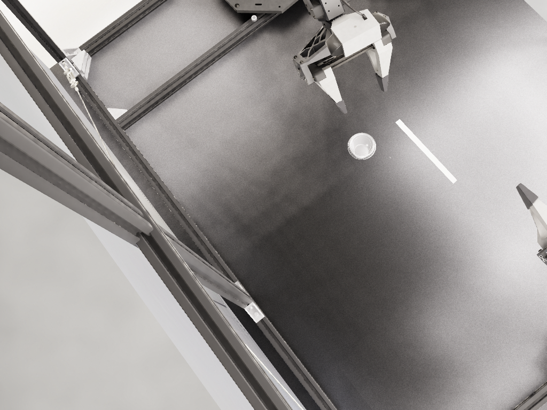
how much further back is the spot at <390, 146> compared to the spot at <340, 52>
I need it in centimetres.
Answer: Something like 29.9 cm.
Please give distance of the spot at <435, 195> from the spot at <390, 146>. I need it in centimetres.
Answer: I'd say 11.9 cm.
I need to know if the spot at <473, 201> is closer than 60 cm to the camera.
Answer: no
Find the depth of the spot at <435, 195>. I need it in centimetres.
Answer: Roughly 114.7 cm.
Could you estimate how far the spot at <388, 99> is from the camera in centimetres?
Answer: Somewhere near 119.6 cm.
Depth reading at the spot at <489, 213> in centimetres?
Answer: Looks like 113.1 cm.
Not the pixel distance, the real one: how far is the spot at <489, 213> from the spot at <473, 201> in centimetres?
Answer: About 3.5 cm, straight-line.
